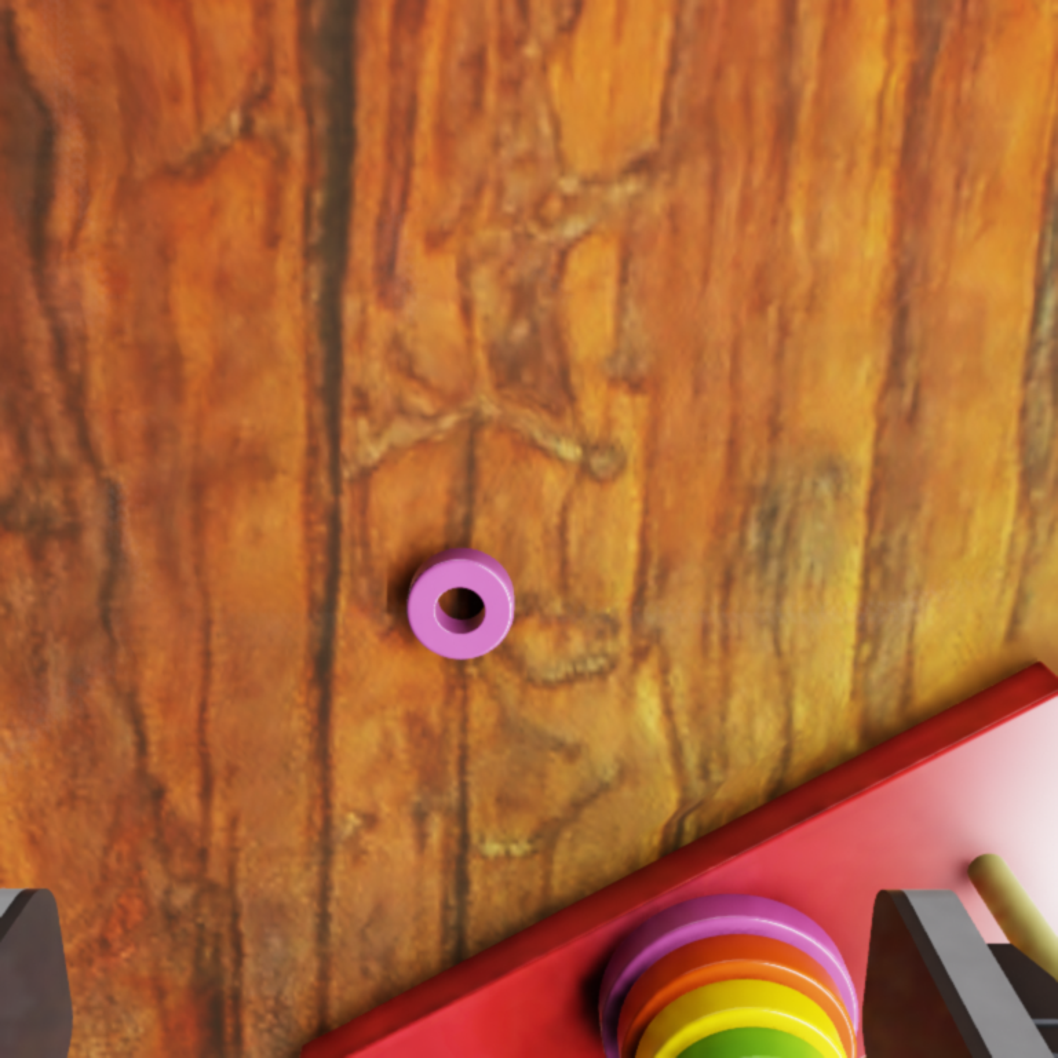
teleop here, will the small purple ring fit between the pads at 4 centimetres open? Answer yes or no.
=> yes
